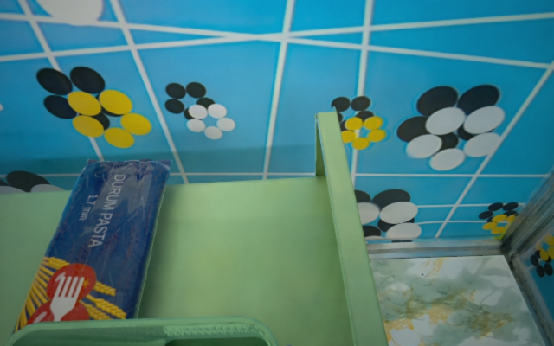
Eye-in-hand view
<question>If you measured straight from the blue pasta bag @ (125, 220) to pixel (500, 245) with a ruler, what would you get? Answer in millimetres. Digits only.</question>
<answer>596</answer>
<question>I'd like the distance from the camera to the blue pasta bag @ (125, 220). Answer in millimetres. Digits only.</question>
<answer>254</answer>
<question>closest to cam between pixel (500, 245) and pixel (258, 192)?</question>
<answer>pixel (258, 192)</answer>
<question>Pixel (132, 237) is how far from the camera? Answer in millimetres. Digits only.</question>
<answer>246</answer>
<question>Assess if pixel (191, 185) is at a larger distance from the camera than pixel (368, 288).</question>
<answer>yes</answer>
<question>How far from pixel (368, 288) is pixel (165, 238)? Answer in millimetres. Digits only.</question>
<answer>175</answer>
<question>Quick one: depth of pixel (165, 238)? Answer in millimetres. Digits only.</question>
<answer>283</answer>
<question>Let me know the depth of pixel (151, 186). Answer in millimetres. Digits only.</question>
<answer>275</answer>
